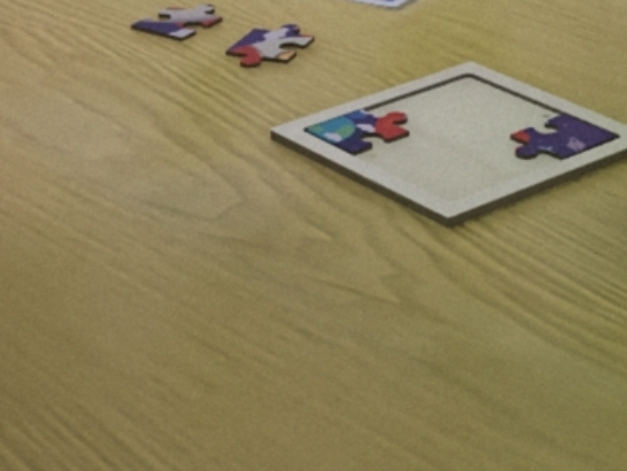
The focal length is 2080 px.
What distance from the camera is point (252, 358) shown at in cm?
68.8

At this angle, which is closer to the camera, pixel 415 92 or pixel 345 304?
pixel 345 304

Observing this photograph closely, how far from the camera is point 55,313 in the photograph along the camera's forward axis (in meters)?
0.72

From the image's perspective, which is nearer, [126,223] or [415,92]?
[126,223]

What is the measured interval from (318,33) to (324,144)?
0.449 ft

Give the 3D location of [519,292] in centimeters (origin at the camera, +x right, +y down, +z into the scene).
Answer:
(7.2, 2.0, 72.4)

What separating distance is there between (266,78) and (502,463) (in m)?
0.32

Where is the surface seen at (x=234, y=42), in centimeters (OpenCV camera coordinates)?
(-3.6, -8.8, 94.6)

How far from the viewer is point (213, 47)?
3.088 ft

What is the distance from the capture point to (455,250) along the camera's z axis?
75.4 centimetres

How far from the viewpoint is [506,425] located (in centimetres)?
64.6

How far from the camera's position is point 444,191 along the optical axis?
792 millimetres

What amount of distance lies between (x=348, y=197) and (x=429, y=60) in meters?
0.14

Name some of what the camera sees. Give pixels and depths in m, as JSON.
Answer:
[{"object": "white puzzle board", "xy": [447, 115], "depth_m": 0.857}]

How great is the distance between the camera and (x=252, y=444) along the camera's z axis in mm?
641

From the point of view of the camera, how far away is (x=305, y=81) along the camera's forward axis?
2.960 ft

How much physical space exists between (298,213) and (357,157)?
50 millimetres

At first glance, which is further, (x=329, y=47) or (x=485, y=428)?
(x=329, y=47)
